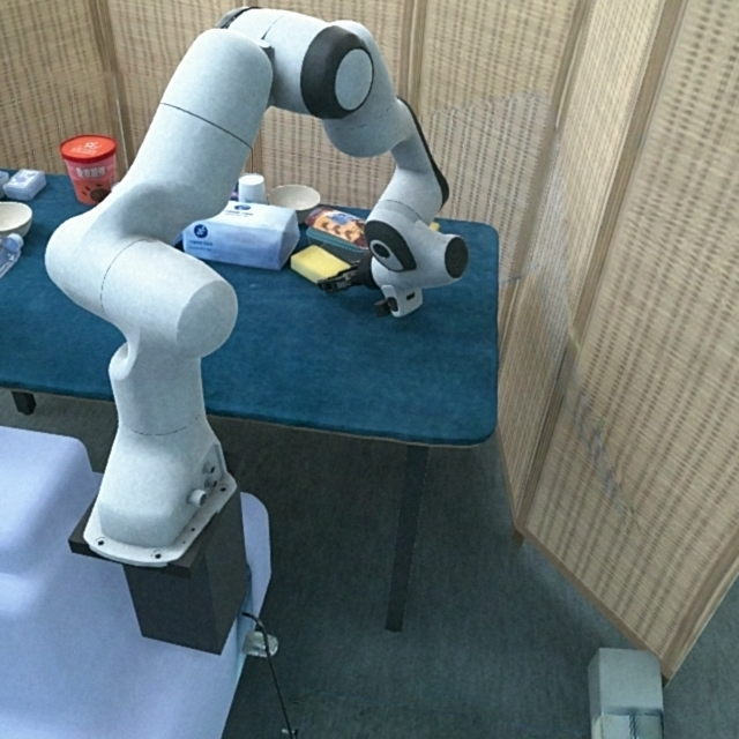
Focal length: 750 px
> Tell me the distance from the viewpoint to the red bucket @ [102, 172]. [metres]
1.66 m.
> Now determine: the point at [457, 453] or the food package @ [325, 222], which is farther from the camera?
The point at [457, 453].
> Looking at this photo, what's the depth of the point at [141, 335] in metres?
0.82 m.
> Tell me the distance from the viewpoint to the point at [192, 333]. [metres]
0.80 m.
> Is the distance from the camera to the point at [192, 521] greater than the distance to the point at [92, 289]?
Yes.
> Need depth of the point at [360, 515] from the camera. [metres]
2.02 m.
